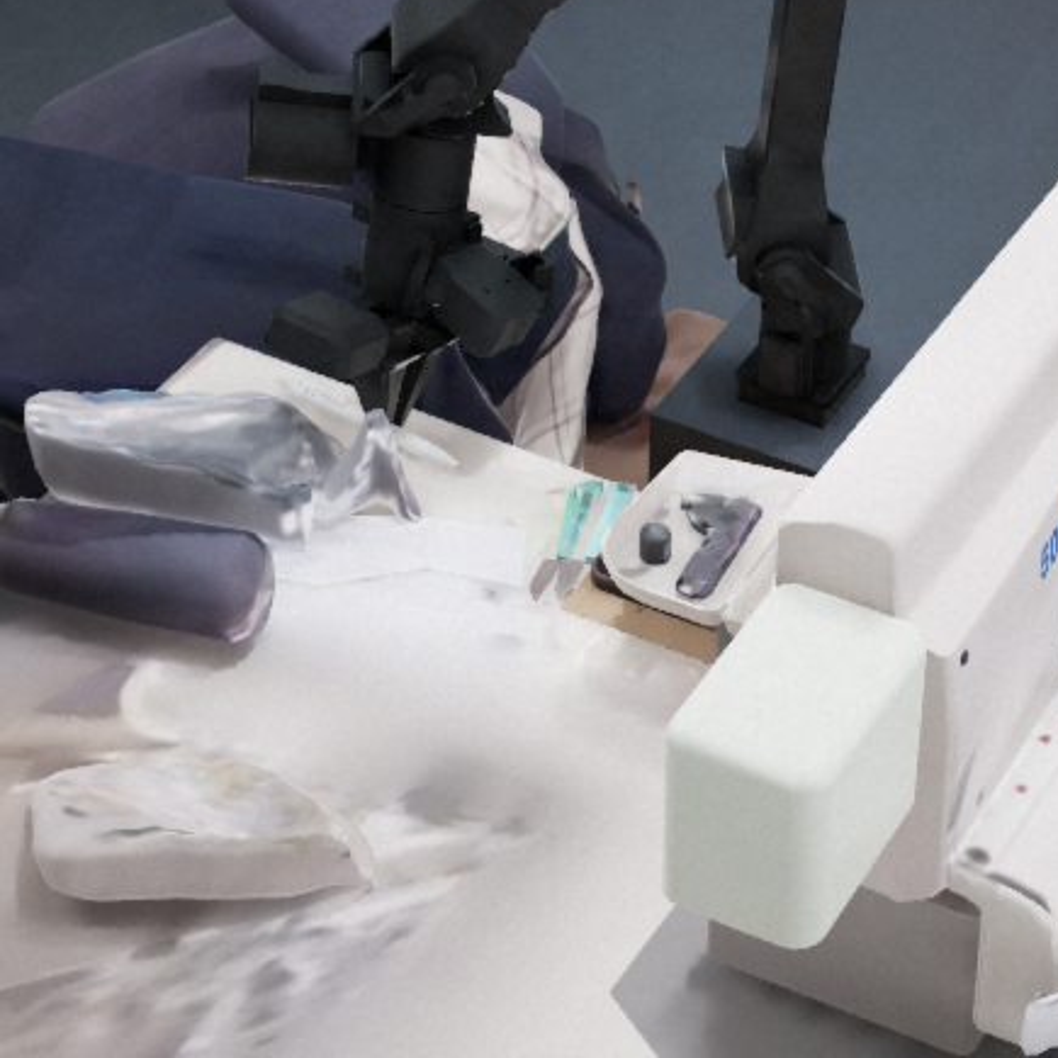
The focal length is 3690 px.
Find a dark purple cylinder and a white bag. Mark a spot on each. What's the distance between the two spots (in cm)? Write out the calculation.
Dark purple cylinder: at (147, 560), depth ≈ 203.3 cm
White bag: at (149, 840), depth ≈ 187.9 cm
Difference in the image plane ≈ 13.8 cm
Depth difference = 203.3 − 187.9 = 15.4 cm
Distance = √(difference in the image plane² + depth difference²) = √(13.8² + 15.4²) = 20.7 cm
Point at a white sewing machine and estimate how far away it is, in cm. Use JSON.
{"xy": [925, 789], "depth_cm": 175.3}
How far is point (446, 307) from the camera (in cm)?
213.7
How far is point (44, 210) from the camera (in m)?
2.430
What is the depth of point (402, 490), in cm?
215.1
